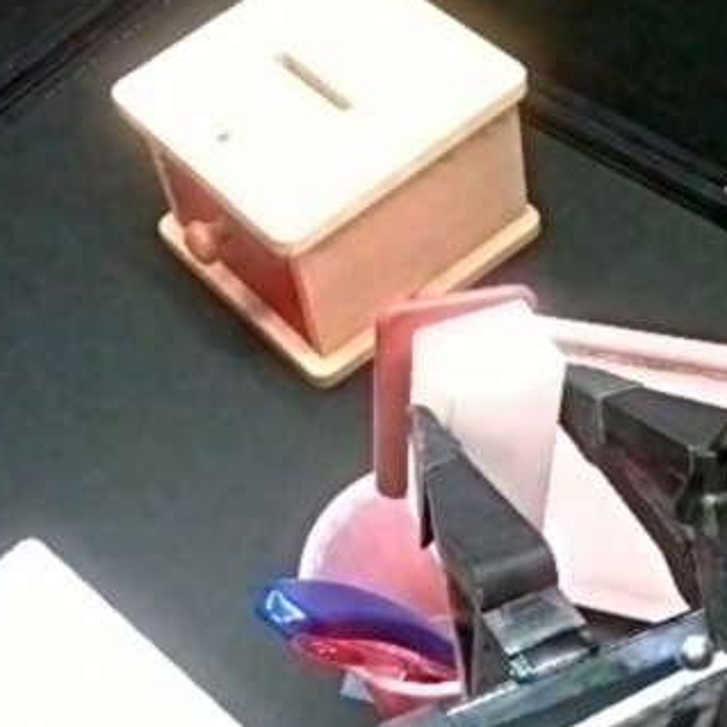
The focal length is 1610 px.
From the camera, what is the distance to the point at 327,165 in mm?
736

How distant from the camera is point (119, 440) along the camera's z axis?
0.796 meters

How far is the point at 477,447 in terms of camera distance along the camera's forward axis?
413mm

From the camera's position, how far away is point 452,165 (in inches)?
30.33

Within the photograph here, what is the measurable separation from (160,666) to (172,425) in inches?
5.44

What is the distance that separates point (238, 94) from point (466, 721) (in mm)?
493

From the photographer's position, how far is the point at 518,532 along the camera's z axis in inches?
14.06

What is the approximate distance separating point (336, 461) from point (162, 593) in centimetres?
10.4

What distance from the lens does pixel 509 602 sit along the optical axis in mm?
351

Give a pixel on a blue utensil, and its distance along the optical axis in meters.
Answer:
(311, 598), 0.559 meters

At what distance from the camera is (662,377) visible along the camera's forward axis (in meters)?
0.771

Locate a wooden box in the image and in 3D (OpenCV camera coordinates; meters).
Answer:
(256, 133), at (-0.051, -0.109, 0.756)

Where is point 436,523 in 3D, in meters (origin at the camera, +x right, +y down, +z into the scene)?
(0.016, 0.036, 0.366)

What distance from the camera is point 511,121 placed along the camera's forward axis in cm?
78.1

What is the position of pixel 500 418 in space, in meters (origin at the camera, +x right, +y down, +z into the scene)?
(0.034, 0.014, 0.409)
